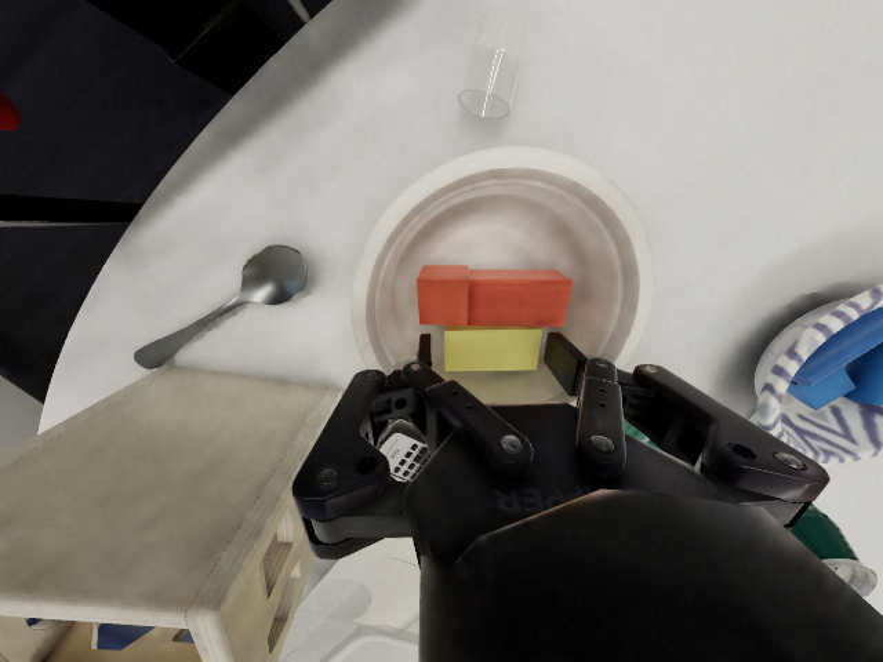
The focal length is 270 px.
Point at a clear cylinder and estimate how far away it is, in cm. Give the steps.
Position in the image: (505, 47)
Endpoints: (469, 57), (519, 70)
Apparent size = √((519 - 469)² + (70 - 57)²) = 52 px
Real size ≈ 2.5 cm
Distance = focal length × real size / apparent size = 270 × 2.5 / 52 = 13.0 cm
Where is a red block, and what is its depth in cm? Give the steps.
Position in the image: (493, 304)
Endpoints: (468, 297), (569, 297)
Apparent size = 569 - 468 = 101 px
Real size ≈ 5.9 cm
Distance = focal length × real size / apparent size = 270 × 5.9 / 101 = 15.8 cm
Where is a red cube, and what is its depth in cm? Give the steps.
Position in the image: (433, 297)
Endpoints: (442, 264), (442, 325)
Apparent size = 325 - 264 = 61 px
Real size ≈ 3.8 cm
Distance = focal length × real size / apparent size = 270 × 3.8 / 61 = 16.8 cm
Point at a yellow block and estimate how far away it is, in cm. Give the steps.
Position in the image: (509, 350)
Endpoints: (444, 348), (539, 348)
Apparent size = 539 - 444 = 95 px
Real size ≈ 5.9 cm
Distance = focal length × real size / apparent size = 270 × 5.9 / 95 = 16.8 cm
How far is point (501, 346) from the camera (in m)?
0.166
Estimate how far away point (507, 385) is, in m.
0.192
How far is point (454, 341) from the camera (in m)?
0.165
